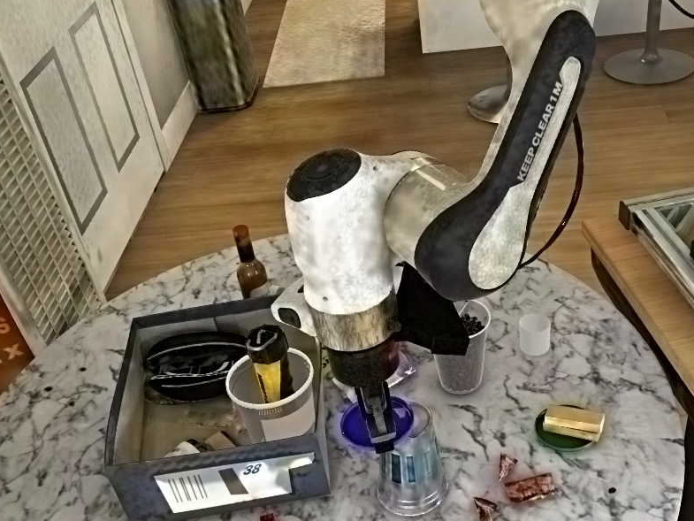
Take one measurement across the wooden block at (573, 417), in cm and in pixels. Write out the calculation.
Physical size ~ 7.8 cm
Endpoints: (545, 413), (603, 423)
Size in pixels = sqrt((603 - 545)**2 + (423 - 413)**2) = 59 px
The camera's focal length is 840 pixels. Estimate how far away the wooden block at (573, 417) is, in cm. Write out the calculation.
Distance = focal length * physical size / size in pixels = 840 * 7.8 / 59 = 111.1 cm
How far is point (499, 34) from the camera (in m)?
0.73
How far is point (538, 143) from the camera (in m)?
0.71
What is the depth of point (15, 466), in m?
1.24
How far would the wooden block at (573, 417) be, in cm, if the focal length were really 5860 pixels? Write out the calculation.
Distance = focal length * physical size / size in pixels = 5860 * 7.8 / 59 = 774.7 cm
